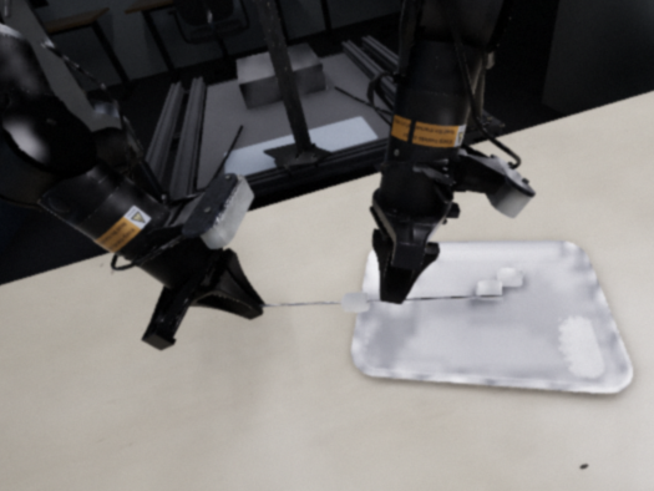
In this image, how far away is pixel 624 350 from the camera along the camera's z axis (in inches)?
12.84

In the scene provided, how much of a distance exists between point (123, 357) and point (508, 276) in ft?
1.510

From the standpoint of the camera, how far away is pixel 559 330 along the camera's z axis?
14.27 inches

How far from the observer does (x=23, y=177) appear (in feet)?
0.929

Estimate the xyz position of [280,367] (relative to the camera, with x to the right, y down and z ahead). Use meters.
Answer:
(-0.049, 0.131, 0.411)

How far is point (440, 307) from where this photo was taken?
0.414 metres

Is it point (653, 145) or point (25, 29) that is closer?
point (25, 29)

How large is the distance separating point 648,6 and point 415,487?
6.828 feet

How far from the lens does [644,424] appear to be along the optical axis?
0.293 metres

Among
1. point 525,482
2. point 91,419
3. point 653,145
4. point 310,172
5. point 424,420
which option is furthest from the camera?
point 310,172

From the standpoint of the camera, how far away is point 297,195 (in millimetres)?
1063

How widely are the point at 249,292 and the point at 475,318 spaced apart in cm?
24.1

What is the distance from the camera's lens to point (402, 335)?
0.400 m

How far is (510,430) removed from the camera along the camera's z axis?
1.029 feet

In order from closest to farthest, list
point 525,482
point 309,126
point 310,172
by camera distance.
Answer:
point 525,482 → point 310,172 → point 309,126

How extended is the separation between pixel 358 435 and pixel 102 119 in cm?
52.2

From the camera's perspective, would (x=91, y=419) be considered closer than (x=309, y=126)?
Yes

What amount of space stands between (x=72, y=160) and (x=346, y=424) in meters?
0.315

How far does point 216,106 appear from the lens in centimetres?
111.8

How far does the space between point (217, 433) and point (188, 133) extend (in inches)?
29.54

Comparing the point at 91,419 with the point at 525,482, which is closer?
the point at 525,482

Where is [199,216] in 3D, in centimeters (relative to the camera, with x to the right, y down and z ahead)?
(-10.0, -2.3, 30.5)

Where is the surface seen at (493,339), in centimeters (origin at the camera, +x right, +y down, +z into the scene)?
(17.0, 9.6, 37.2)
